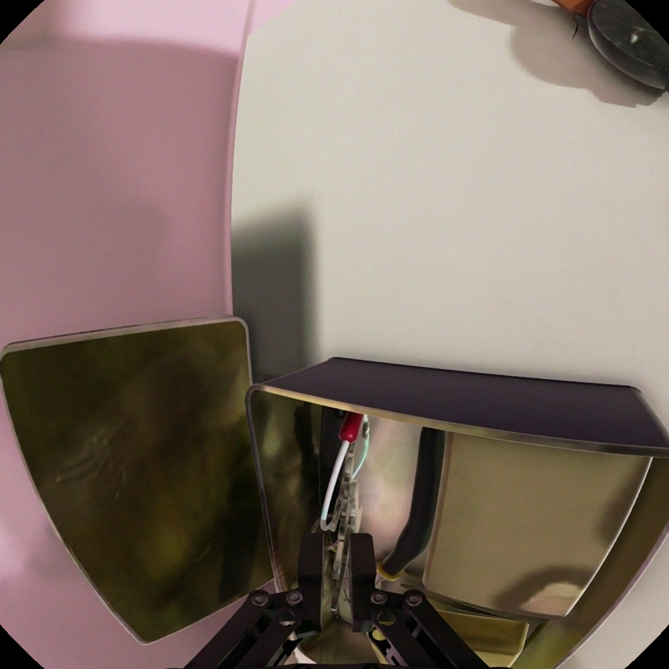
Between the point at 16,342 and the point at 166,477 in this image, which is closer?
the point at 16,342

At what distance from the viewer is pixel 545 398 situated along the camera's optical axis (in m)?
0.070

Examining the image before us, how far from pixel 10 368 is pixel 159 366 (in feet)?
0.256

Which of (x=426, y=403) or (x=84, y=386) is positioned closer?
(x=426, y=403)

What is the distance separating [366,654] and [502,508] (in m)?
0.193

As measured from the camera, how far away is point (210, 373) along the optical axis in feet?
0.520

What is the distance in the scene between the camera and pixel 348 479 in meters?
0.093

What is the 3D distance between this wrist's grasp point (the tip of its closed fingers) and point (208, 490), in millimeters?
104

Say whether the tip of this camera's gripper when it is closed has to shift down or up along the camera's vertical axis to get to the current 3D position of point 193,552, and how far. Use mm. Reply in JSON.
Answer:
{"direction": "down", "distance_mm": 64}

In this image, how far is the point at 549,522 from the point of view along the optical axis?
0.208ft

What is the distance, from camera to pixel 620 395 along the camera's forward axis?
0.061 metres

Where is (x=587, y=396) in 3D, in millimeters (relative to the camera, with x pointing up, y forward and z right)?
(-18, 65, 73)

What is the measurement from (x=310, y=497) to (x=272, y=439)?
47 mm

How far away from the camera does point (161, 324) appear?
0.453ft

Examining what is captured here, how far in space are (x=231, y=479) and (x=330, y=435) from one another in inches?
3.53

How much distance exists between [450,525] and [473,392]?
48 millimetres

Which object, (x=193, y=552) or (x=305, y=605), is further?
(x=193, y=552)

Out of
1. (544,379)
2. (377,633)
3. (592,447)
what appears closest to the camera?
(592,447)

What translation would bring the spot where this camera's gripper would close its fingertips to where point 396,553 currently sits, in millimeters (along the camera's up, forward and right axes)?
(-25, 23, 28)

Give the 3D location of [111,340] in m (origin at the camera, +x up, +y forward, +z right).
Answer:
(-0.003, 0.116, -0.104)

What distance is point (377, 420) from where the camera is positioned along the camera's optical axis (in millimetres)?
127

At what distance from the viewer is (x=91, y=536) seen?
3.97 inches

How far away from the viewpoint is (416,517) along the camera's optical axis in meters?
0.107

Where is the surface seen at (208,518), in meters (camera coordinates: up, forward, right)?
(-0.117, 0.158, -0.080)

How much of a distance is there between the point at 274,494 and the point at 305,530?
0.040m

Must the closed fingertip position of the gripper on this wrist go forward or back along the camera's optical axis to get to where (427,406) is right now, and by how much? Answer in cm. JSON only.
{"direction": "back", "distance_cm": 1.7}

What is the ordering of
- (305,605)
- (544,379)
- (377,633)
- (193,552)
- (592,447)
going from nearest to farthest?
1. (592,447)
2. (305,605)
3. (544,379)
4. (377,633)
5. (193,552)
